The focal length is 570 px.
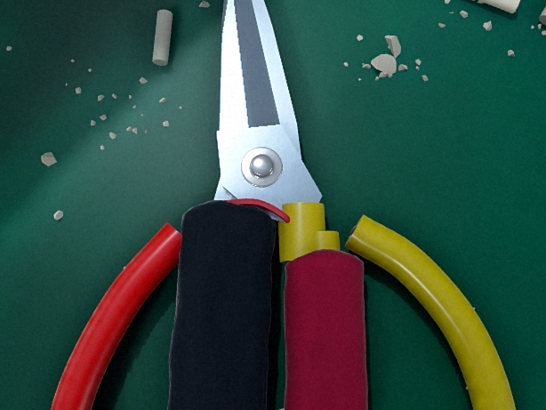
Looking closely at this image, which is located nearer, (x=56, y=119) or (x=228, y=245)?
(x=228, y=245)

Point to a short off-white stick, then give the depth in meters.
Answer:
(166, 24), 0.169 meters

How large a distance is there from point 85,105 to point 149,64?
2.2 centimetres

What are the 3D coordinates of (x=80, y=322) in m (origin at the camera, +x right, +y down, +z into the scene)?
(-0.053, 0.032, 0.157)

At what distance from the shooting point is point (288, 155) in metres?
0.154

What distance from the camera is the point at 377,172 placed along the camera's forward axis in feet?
0.542

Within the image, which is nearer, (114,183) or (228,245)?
(228,245)

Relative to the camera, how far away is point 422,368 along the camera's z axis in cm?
15.5

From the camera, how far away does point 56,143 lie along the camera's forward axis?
0.167 m

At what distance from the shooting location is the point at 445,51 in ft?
0.566

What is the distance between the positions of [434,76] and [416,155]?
1.00 inches

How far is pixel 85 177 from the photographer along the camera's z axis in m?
0.165

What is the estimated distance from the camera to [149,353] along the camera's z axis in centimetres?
15.6

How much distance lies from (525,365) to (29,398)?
0.133 m

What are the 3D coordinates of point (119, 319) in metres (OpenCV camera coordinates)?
(-0.038, 0.029, 0.144)

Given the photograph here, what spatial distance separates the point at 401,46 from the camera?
17.3 cm

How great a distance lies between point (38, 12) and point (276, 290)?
0.110 meters
